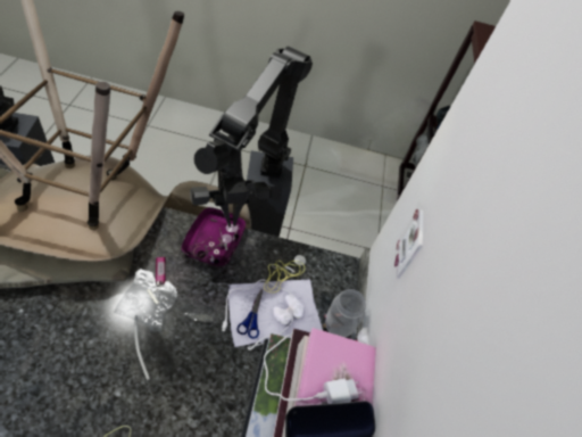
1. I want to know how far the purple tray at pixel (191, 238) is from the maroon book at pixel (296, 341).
Around 41.6 centimeters.
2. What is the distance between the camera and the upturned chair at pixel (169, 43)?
Around 101.3 centimeters.
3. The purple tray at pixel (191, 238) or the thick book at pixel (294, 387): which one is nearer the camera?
The thick book.
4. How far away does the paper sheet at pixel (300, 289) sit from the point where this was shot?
Around 114.1 centimeters.
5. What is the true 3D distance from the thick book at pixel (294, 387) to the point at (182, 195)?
Around 65.9 centimeters.
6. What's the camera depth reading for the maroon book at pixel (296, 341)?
Around 95.1 centimeters.
